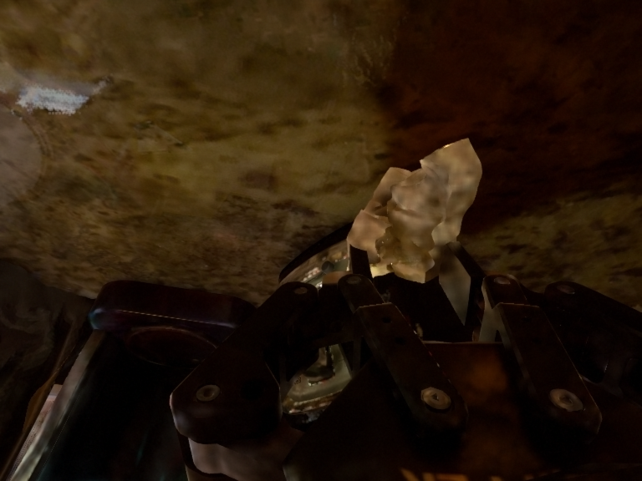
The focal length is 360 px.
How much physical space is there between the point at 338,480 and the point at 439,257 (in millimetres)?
118

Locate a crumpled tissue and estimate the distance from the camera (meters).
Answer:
(389, 232), 0.164 meters

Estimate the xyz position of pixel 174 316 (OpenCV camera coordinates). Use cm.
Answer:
(-17.2, 9.0, 41.8)

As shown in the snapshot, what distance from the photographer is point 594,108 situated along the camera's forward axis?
255 millimetres

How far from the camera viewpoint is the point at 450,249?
0.15 metres

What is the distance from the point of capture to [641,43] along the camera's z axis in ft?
0.73

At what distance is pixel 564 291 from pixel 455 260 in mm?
41

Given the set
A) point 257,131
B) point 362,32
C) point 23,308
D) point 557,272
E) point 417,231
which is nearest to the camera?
point 417,231

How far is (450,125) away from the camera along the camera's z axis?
26.9cm

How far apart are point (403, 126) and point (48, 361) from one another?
0.52 metres

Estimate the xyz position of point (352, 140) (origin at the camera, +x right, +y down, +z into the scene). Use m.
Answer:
(0.025, -0.079, 0.281)

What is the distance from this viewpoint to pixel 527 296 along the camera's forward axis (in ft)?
0.40

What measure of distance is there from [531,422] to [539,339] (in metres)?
0.02

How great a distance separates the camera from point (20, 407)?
446 millimetres

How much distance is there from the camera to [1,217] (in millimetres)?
363

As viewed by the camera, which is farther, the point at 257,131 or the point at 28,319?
the point at 28,319

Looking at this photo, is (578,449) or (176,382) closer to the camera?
(578,449)

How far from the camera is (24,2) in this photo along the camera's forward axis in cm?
21.9
